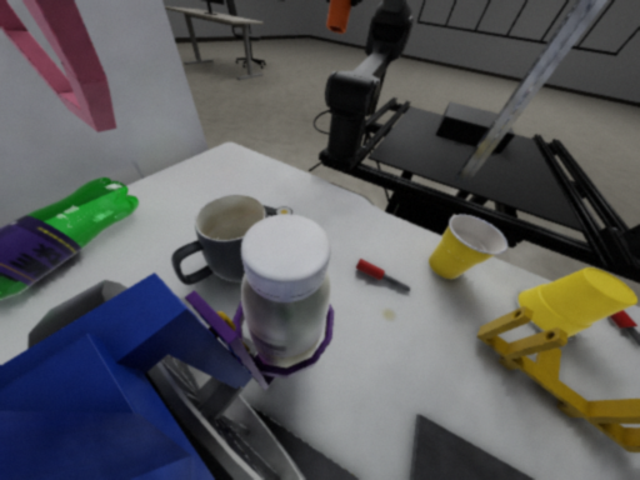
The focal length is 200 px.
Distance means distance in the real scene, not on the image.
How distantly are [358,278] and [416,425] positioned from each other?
16.7 centimetres

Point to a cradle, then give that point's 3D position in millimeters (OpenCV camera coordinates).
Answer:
[94, 91], at (-62, -41, 56)

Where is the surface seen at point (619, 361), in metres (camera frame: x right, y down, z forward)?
(0.388, 0.158, 0.263)

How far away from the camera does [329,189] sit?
0.443m

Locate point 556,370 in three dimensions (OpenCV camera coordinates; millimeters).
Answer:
(269, 148, 230)

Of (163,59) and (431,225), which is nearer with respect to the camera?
(163,59)

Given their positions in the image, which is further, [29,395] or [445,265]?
[445,265]

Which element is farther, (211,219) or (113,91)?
(113,91)

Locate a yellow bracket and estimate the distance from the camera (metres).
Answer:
(601, 419), 0.195 metres

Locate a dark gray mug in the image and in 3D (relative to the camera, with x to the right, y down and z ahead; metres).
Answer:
(224, 245), at (-0.101, 0.006, 0.214)

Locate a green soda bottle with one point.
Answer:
(56,243)

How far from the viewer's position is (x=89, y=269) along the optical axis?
26.7 cm

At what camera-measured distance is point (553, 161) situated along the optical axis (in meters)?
0.663

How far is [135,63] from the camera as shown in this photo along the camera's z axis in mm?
348

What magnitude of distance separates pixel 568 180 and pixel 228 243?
90.6cm

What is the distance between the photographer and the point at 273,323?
96 mm

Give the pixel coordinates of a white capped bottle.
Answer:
[269,246]

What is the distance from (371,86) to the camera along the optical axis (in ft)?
1.240

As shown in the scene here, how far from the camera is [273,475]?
128mm

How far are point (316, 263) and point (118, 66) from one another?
1.658 ft

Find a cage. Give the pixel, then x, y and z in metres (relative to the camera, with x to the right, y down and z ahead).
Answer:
[238,346], at (-0.030, 0.039, 0.075)

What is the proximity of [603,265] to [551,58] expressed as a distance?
392 millimetres

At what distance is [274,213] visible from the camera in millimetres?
331
